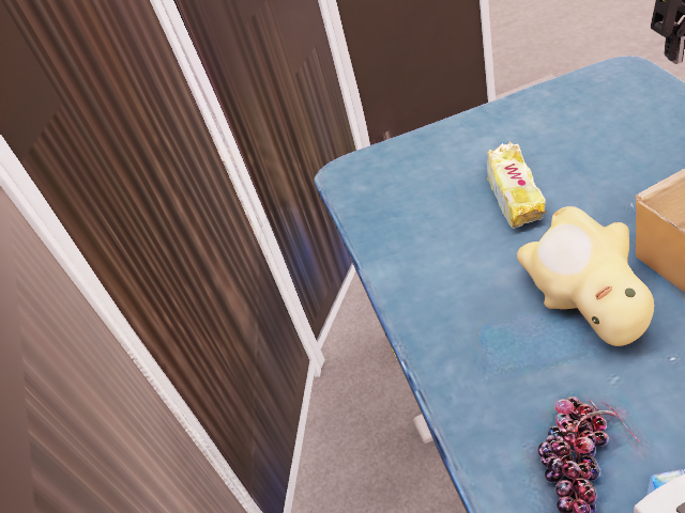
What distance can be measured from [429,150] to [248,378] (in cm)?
60.1

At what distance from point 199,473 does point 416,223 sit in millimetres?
538

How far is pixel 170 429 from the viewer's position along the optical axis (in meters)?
0.979

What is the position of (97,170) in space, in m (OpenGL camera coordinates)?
(-0.342, 0.120, -0.929)

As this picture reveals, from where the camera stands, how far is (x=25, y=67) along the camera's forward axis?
0.799 m

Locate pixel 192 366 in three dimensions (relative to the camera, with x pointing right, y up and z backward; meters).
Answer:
(-0.261, -0.191, -1.156)

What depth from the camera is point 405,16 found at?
6.086ft

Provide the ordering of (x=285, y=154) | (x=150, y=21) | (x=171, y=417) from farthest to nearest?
(x=285, y=154) > (x=150, y=21) > (x=171, y=417)

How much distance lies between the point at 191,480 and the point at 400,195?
1.961 feet

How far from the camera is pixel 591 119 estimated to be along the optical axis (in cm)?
123.7

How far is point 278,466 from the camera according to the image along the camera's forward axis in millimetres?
1531

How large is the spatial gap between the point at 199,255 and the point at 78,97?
1.300ft

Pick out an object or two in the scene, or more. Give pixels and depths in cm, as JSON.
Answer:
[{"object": "yellow plush duck", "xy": [575, 275], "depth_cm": 88.5}]

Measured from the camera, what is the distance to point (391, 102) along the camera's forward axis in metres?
1.995

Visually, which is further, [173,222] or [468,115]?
[468,115]

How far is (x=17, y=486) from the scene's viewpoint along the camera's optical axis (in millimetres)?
436

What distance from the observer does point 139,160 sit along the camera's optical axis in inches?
40.97
